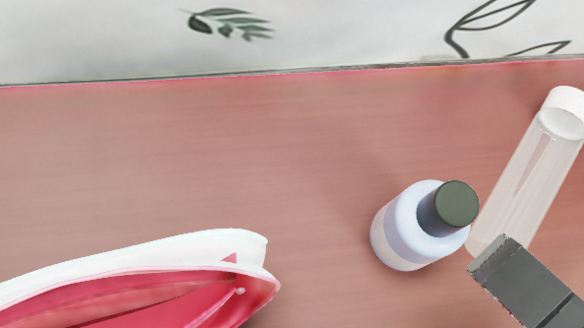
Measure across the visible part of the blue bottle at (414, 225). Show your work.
Physical size ≈ 4.3 cm
Endpoints: (396, 197), (436, 260)
Apparent size = sqrt((436 - 396)^2 + (260 - 197)^2) = 75 px
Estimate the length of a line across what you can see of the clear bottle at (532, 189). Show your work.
Physical size ≈ 3.6 cm
Endpoints: (502, 173), (552, 201)
Apparent size = sqrt((552 - 502)^2 + (201 - 173)^2) = 57 px
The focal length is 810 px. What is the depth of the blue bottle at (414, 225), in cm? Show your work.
Distance from the camera = focal length * physical size / apparent size = 810 * 4.3 / 75 = 46.4 cm
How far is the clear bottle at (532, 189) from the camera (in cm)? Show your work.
Distance from the camera = focal length * physical size / apparent size = 810 * 3.6 / 57 = 51.2 cm
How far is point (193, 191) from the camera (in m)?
0.500
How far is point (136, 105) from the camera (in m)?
0.506
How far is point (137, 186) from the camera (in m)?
0.493
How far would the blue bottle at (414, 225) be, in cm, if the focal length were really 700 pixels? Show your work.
Distance from the camera = focal length * physical size / apparent size = 700 * 4.3 / 75 = 40.1 cm
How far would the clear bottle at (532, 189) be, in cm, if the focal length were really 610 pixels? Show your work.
Distance from the camera = focal length * physical size / apparent size = 610 * 3.6 / 57 = 38.5 cm
